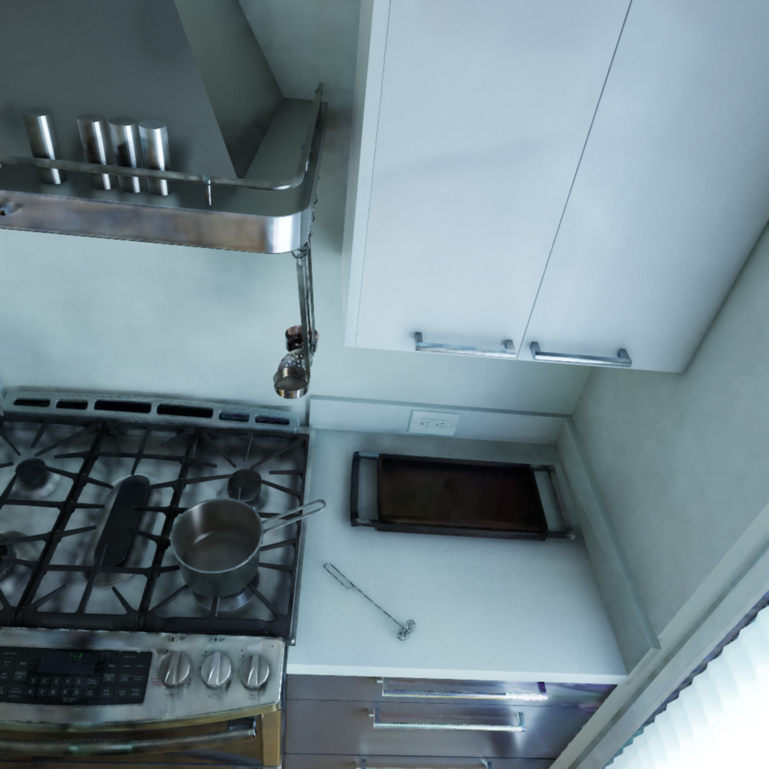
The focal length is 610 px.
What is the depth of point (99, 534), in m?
1.325
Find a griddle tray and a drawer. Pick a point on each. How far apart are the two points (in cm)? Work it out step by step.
Griddle tray: pixel (505, 511), depth ≈ 145.6 cm
Drawer: pixel (544, 734), depth ≈ 145.3 cm
Gap across the image ≈ 53.6 cm
Depth gap = 145.6 − 145.3 = 0.3 cm
Total distance = √(gap across the image² + depth gap²) = √(53.6² + 0.3²) = 53.6 cm
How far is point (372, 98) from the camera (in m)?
0.809
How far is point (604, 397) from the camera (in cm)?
144.3
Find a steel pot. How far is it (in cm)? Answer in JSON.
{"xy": [228, 535], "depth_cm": 128.5}
